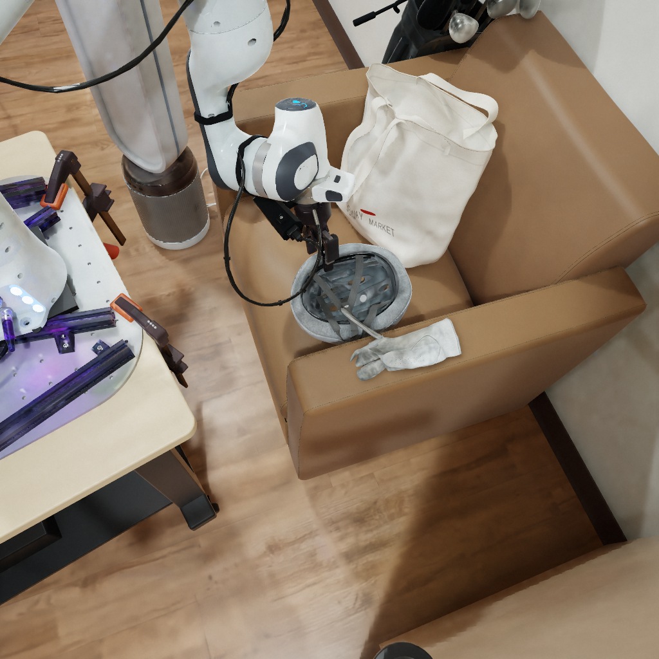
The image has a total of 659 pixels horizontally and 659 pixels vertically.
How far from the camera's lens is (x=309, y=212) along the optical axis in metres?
1.026

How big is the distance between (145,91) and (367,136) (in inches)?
20.86

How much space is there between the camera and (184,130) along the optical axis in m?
1.475

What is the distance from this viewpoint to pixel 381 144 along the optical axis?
1.090m

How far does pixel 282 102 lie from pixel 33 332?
0.533 meters

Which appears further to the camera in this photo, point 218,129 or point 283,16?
point 218,129

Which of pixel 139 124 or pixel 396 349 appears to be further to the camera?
pixel 139 124

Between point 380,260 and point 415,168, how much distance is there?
0.199m

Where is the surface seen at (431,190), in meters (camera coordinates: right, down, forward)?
(0.207, -0.282, 1.095)

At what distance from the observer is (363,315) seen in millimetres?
1175

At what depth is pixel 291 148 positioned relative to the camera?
0.872 m

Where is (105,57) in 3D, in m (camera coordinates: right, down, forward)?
(-0.523, -0.633, 1.259)

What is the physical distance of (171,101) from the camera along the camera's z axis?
1358 millimetres

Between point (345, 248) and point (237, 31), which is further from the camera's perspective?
point (345, 248)

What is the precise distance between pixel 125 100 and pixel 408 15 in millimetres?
723

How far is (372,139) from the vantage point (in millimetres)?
1196

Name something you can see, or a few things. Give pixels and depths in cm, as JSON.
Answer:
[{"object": "cream tote bag", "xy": [420, 129], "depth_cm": 100.0}, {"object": "white tower fan", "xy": [168, 212], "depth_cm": 165.1}, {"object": "iron club", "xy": [458, 32], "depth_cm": 114.5}]

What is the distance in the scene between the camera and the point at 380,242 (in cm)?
126.9
